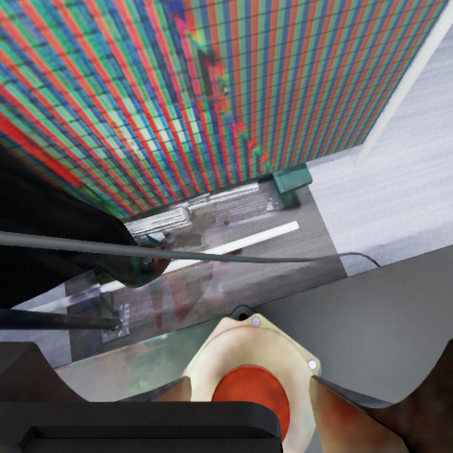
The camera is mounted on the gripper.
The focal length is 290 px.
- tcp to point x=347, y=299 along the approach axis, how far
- 9.9 cm
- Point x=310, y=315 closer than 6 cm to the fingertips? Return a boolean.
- False
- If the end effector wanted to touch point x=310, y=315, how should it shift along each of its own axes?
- 5.0 cm to the right, 3.2 cm down and 9.0 cm forward
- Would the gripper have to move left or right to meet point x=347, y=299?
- Right
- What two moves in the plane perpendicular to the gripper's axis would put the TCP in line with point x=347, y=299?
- 8.3 cm to the right and 2.2 cm down
